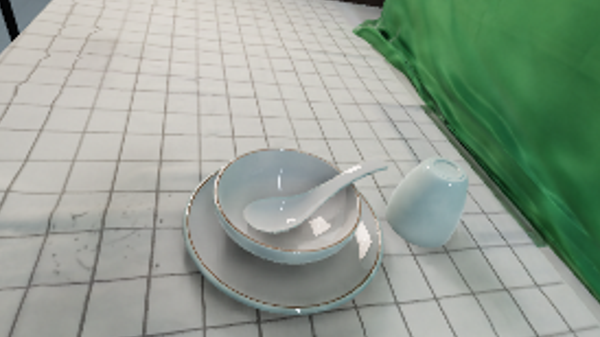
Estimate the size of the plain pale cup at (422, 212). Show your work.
Physical size ≈ 9.1 cm
Opposite edges: (408, 242), (449, 159)
Apparent size = √((449 - 408)² + (242 - 159)²) = 93 px
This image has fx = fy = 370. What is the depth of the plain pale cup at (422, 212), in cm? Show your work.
Depth = focal length · physical size / apparent size = 370 · 9.1 / 93 = 36.2 cm
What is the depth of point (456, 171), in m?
0.350
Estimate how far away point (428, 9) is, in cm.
64.4
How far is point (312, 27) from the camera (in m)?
0.797
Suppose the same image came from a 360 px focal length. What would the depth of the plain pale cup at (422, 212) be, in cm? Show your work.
Depth = focal length · physical size / apparent size = 360 · 9.1 / 93 = 35.2 cm
